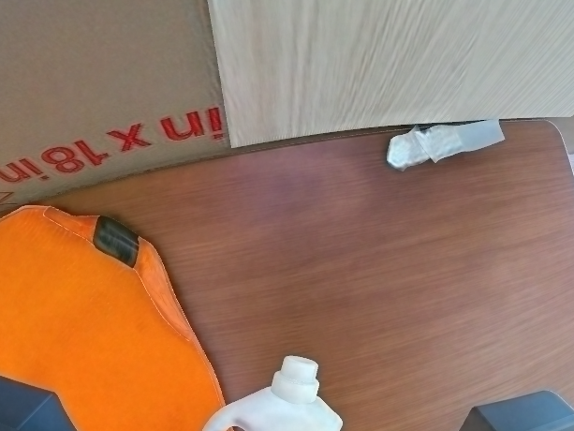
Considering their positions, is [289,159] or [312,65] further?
[289,159]

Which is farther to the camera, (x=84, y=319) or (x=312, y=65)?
(x=84, y=319)

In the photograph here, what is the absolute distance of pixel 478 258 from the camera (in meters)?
0.201

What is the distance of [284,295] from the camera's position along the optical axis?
0.630 ft

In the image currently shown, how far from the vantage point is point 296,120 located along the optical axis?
0.188m

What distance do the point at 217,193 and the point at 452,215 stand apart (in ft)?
0.490

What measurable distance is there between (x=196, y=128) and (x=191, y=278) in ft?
0.279

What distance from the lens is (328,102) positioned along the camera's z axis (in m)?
0.177

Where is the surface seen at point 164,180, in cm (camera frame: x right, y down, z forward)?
(-7.6, -2.2, 20.2)

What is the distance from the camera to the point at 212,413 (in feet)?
0.566

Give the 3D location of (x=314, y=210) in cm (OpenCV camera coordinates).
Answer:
(1.6, -0.3, 20.2)

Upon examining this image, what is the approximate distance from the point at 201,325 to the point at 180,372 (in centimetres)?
3.1

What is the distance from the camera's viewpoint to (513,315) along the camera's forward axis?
0.638 ft

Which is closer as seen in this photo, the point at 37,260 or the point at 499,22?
the point at 499,22

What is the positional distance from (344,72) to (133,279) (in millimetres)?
163

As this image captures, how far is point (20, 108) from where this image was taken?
4.72 inches

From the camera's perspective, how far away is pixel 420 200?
0.206 metres

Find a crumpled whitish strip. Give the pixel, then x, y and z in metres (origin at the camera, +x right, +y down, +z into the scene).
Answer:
[472, 138], at (0.130, -0.055, 0.213)
